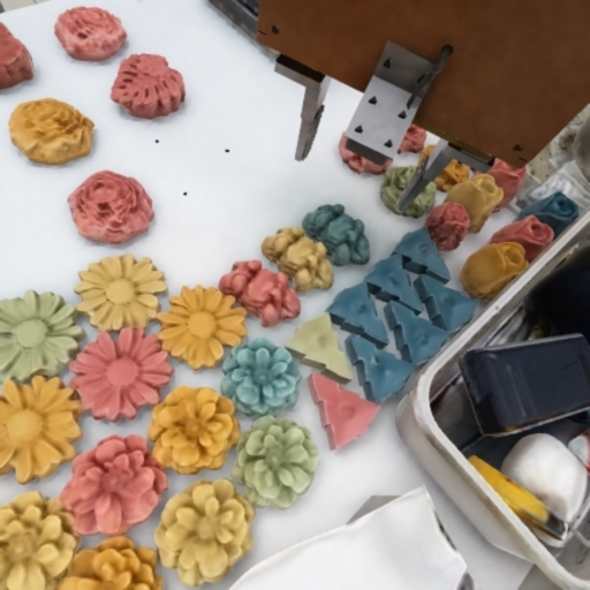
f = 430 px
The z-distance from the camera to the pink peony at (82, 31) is 35.2 cm.
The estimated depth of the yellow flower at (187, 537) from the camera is 22.4 cm.
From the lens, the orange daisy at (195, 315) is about 28.0 cm away.
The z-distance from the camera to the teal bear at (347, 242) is 31.8 cm.
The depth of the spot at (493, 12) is 17.1 cm.
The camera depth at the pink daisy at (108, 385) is 25.2 cm.
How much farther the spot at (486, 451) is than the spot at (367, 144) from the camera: 5.5 cm.
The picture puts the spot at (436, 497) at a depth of 27.0 cm.
